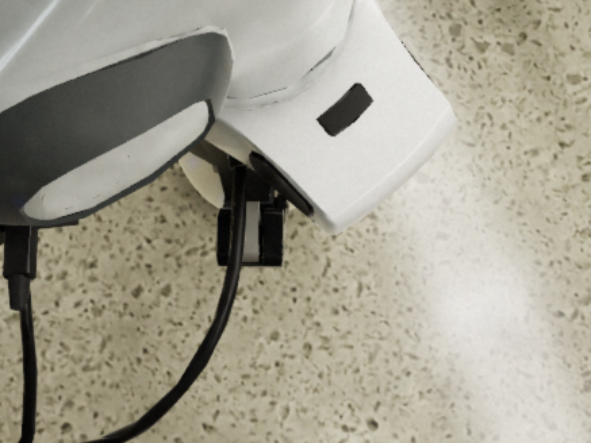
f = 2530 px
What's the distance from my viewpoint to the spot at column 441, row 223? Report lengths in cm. 120.0 cm.
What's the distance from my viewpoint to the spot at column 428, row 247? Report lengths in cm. 119.4 cm.
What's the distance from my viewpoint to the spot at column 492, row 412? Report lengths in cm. 116.4 cm.
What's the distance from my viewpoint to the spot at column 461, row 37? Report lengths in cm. 123.9 cm.
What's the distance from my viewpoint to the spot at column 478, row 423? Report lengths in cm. 116.2 cm.
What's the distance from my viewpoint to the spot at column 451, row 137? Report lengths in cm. 121.8 cm.
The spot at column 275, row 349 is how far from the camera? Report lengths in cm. 117.0 cm.
